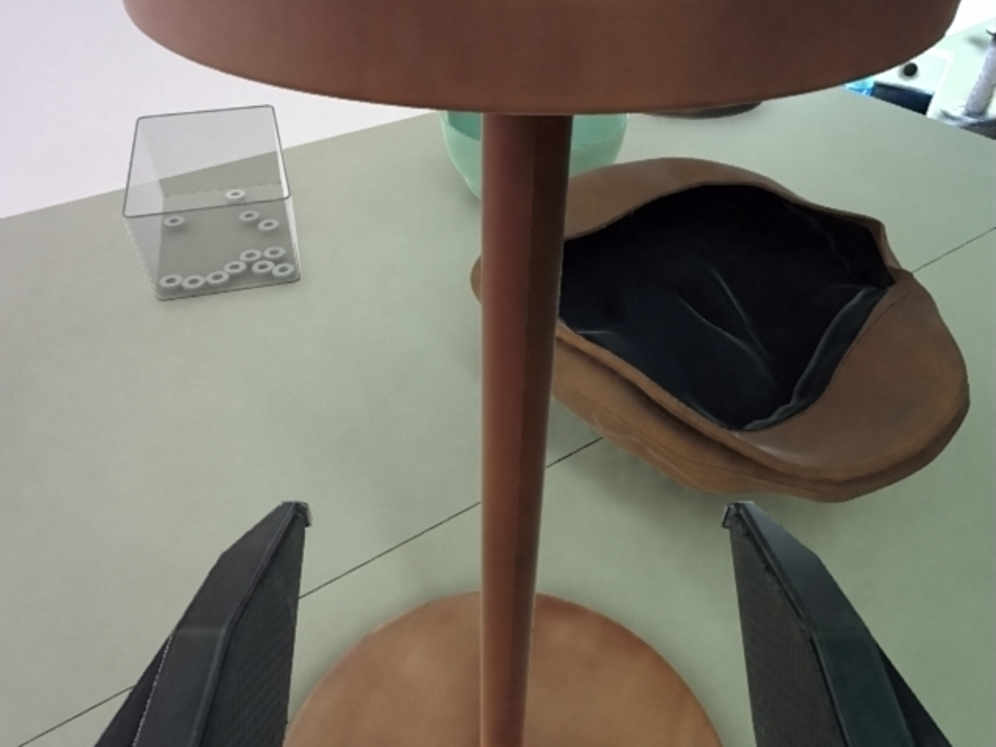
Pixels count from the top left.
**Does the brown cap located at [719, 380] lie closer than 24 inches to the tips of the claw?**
Yes.

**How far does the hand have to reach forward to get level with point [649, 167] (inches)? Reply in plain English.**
The axial distance from the jaws to point [649, 167] is 12.4 inches.

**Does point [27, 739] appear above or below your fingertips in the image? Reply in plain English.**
In the image, point [27, 739] is below the fingertips.

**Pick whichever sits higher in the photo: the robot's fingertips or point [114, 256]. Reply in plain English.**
In the photo, point [114, 256] appears higher than the robot's fingertips.

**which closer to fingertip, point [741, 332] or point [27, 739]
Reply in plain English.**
Of point [741, 332] and point [27, 739], the fingers are closer to point [27, 739].

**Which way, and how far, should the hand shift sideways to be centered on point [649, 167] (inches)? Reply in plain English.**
The side-to-side move that centers the gripper on point [649, 167] is 3.1 inches right.

